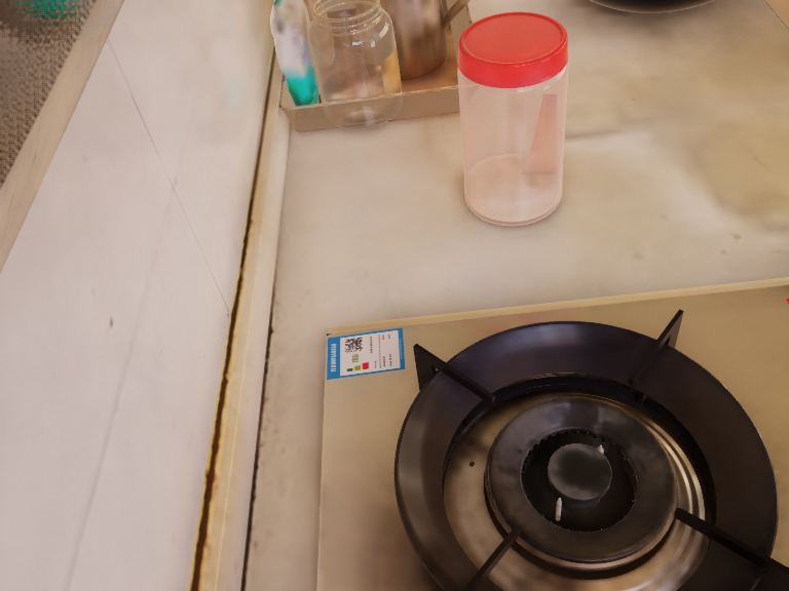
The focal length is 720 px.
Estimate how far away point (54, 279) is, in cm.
34.5
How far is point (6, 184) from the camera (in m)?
0.156
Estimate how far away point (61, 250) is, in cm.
35.4
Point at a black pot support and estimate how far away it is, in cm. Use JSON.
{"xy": [733, 493], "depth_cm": 46.9}
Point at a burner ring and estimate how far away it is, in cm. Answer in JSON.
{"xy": [603, 426], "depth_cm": 52.1}
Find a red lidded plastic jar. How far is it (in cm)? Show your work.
Position in the image: (508, 185)
Edges: (462, 148), (563, 142)
Size in the image = sqrt((563 - 462)^2 + (148 - 142)^2) = 101 px
Real size ≈ 9.5 cm
Depth = focal length * real size / size in the image = 720 * 9.5 / 101 = 67.7 cm
